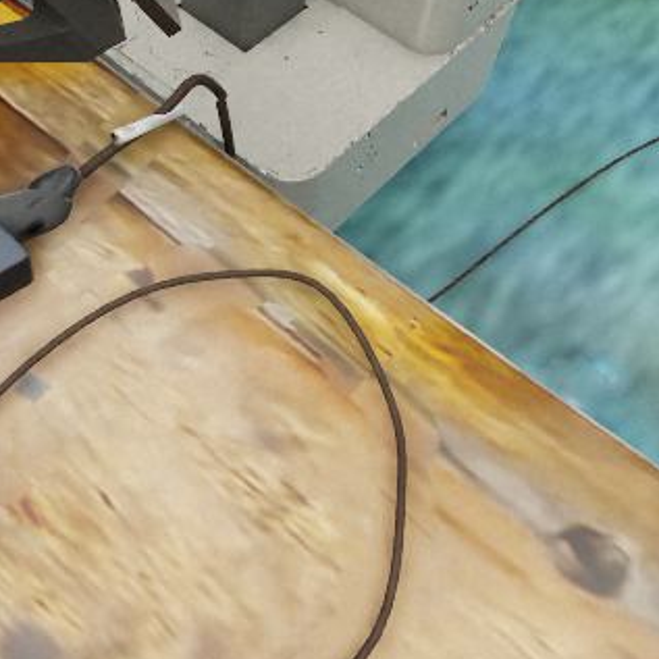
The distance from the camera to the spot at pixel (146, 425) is 0.375 meters.
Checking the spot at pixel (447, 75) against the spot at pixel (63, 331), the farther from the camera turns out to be the spot at pixel (447, 75).
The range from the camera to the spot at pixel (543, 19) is 1.532 meters.
